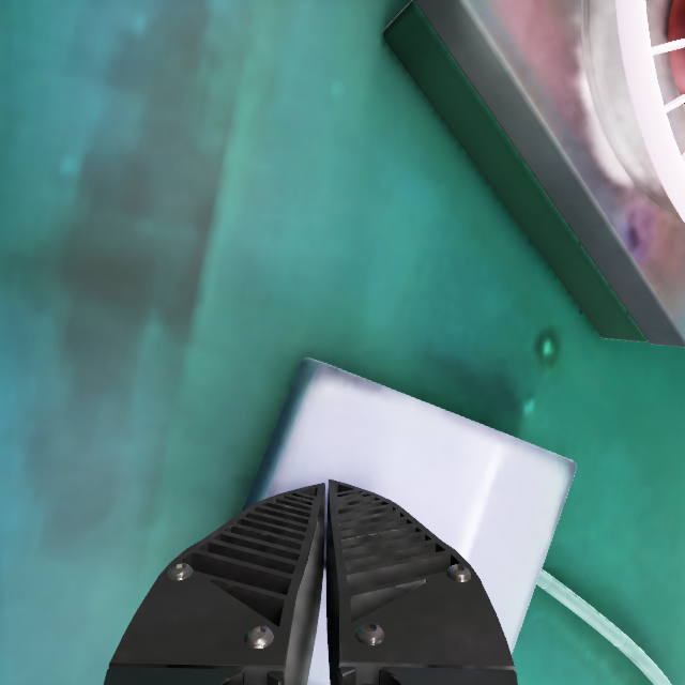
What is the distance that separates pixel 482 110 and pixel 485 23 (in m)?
0.023

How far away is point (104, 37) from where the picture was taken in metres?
0.118

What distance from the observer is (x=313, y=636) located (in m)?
0.103

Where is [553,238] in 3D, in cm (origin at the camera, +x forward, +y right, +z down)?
(15.8, 6.5, -3.2)

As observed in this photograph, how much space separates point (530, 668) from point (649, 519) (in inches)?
2.90

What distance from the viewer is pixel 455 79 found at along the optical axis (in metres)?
0.135

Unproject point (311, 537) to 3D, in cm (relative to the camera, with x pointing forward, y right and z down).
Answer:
(9.7, -0.6, 3.7)

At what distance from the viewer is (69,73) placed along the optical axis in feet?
0.380

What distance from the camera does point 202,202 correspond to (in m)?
0.129

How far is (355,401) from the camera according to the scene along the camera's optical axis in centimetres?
12.9

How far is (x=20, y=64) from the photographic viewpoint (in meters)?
0.112

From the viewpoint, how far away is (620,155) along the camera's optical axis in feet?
0.443

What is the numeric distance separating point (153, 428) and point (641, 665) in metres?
0.188

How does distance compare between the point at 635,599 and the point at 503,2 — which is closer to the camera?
the point at 503,2

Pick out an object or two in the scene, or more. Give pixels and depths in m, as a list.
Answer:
- cord (649, 671): 0.183 m

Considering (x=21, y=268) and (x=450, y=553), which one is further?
(x=21, y=268)

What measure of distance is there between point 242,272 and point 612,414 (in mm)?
146

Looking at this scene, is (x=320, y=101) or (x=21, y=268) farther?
(x=320, y=101)
